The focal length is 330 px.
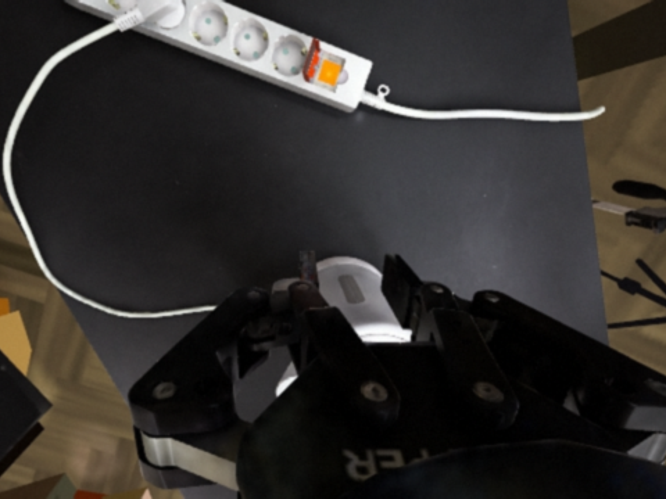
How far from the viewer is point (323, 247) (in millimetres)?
433

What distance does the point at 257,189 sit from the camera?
40.3 centimetres

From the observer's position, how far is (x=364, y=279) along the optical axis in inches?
14.40

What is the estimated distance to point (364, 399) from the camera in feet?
0.231

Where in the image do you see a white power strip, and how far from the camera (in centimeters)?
[233,38], 33.4 centimeters

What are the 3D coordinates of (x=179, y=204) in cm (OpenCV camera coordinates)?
(-19.4, -5.7, 39.6)

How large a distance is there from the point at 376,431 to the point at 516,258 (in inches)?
18.18

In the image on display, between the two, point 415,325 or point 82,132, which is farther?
point 82,132

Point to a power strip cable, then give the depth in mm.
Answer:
(391, 107), 376 mm

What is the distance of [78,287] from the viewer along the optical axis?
407 mm

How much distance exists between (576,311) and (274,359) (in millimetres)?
432

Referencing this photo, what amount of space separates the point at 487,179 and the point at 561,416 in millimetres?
400

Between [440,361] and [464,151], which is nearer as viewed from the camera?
[440,361]

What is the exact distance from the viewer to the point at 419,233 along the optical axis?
17.44 inches

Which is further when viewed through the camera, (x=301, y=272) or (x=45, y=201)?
(x=45, y=201)

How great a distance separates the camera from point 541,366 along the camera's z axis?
0.377 ft

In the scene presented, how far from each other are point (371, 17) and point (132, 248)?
0.397 meters

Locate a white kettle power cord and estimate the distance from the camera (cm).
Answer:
(89, 38), 28.6 cm

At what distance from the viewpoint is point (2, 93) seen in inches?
13.35

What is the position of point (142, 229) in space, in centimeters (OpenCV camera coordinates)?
(-24.5, -2.6, 39.8)
